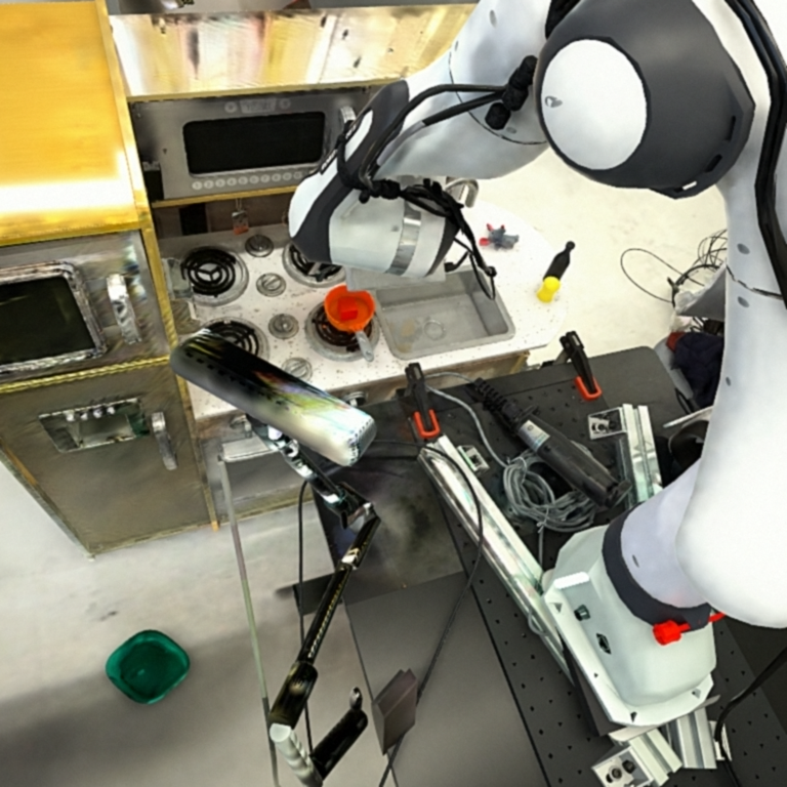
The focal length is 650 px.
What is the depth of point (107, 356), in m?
0.845
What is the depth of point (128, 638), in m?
1.344
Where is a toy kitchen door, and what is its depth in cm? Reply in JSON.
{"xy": [121, 485], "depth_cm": 118.1}
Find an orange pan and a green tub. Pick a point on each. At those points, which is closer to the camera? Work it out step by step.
Orange pan: pixel (331, 302), depth ~ 117.5 cm
Green tub: pixel (147, 665), depth ~ 136.4 cm
Compare the depths: 117.5 < 136.4
Answer: orange pan
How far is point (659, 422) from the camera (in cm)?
99.6
